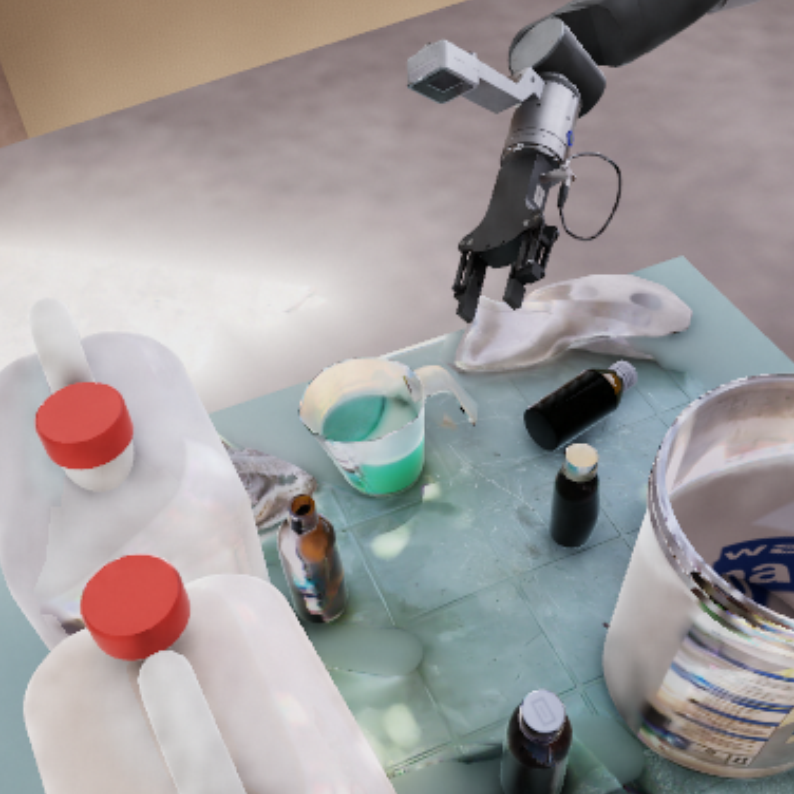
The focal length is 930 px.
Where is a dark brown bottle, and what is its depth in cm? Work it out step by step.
Position in the image: (520, 767)
Endpoints: (502, 751), (565, 765)
Span in the image = sqrt((565 - 502)**2 + (765 - 751)**2) = 65 px
True span ~ 4.3 cm
Distance from the camera = focal length * true span / span in the image = 930 * 4.3 / 65 = 61.5 cm
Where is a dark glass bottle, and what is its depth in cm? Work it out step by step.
Position in the image: (600, 395)
Endpoints: (530, 436), (620, 377)
Span in the image = sqrt((620 - 530)**2 + (436 - 377)**2) = 108 px
True span ~ 10.6 cm
Distance from the camera = focal length * true span / span in the image = 930 * 10.6 / 108 = 91.3 cm
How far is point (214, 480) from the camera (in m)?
0.547
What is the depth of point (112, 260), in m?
2.256
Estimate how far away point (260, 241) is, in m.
2.296
